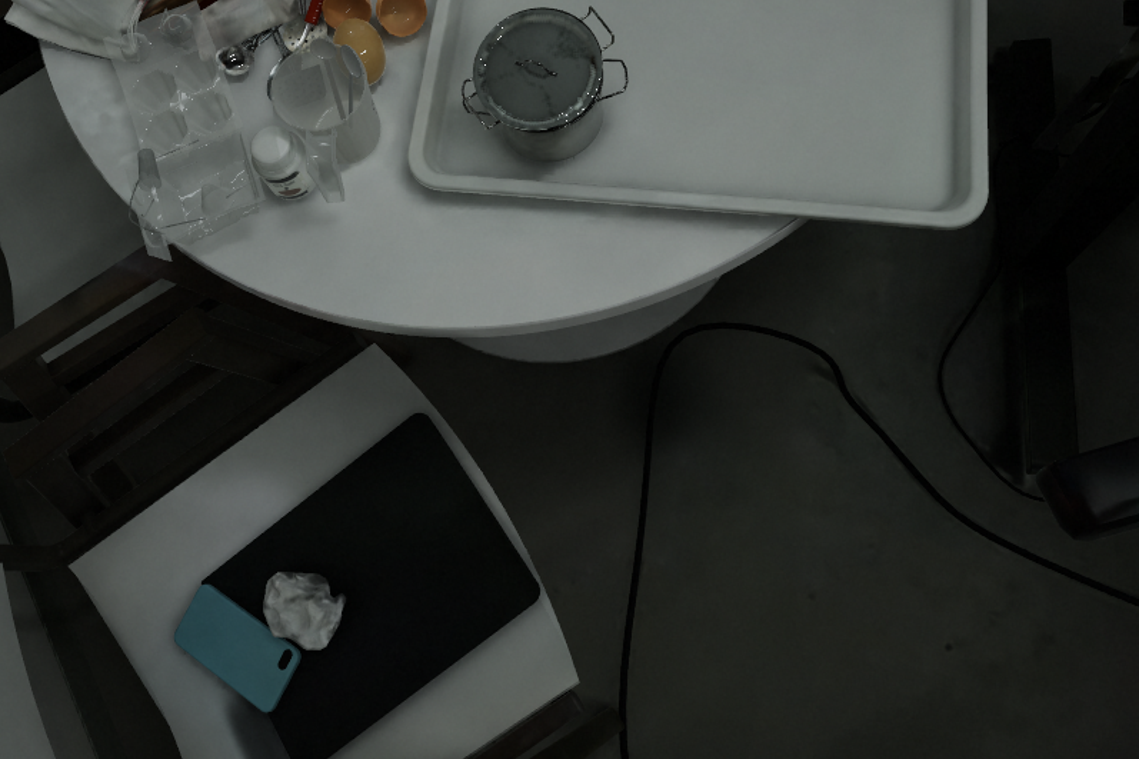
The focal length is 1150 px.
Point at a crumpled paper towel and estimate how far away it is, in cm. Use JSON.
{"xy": [309, 605], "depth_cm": 116.5}
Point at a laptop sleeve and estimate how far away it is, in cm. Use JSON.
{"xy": [406, 573], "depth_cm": 117.6}
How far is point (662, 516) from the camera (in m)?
1.548
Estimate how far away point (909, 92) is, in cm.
92.4
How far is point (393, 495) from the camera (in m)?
1.203
